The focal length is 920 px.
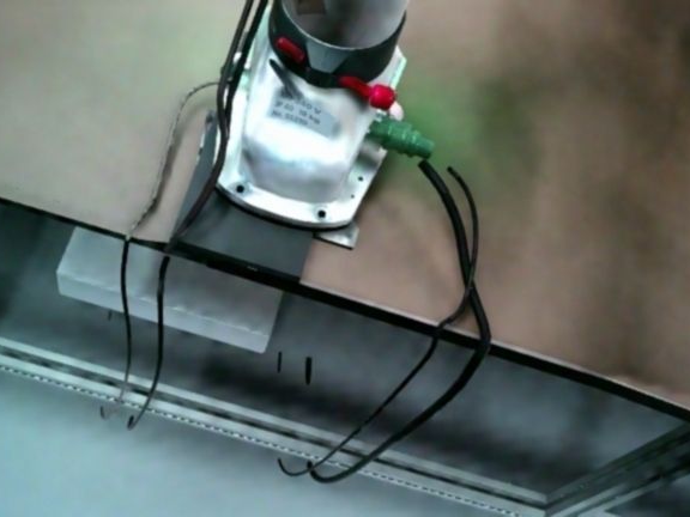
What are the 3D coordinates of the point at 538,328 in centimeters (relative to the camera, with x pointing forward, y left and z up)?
(88.9, -18.7, -6.8)

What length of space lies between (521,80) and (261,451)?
0.78 metres

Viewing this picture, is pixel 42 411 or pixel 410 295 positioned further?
pixel 42 411

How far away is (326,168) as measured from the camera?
2.709ft

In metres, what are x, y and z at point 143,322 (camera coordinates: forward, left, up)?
(1.561, 0.345, -0.110)

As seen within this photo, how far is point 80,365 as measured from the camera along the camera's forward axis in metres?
1.36

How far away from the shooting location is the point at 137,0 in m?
0.96

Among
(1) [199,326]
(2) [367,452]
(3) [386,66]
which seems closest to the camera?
(3) [386,66]

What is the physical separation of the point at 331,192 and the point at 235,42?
163 millimetres

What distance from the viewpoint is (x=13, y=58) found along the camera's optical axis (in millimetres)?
895

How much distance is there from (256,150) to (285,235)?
0.09 metres

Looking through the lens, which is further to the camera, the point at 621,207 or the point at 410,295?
the point at 621,207

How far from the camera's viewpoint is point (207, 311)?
4.882 ft

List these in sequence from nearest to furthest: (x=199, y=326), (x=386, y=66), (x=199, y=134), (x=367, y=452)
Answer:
1. (x=386, y=66)
2. (x=199, y=134)
3. (x=367, y=452)
4. (x=199, y=326)

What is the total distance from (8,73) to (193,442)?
775 mm

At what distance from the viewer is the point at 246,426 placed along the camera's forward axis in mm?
1377

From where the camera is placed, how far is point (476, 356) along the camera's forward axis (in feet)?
2.84

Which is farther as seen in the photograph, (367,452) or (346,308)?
(367,452)

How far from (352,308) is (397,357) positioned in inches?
30.61

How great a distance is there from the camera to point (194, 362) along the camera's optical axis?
1550mm

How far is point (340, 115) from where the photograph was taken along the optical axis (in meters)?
0.82

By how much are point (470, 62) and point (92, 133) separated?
1.374ft

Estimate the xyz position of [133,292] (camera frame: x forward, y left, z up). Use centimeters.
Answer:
(147.5, 34.2, -5.5)
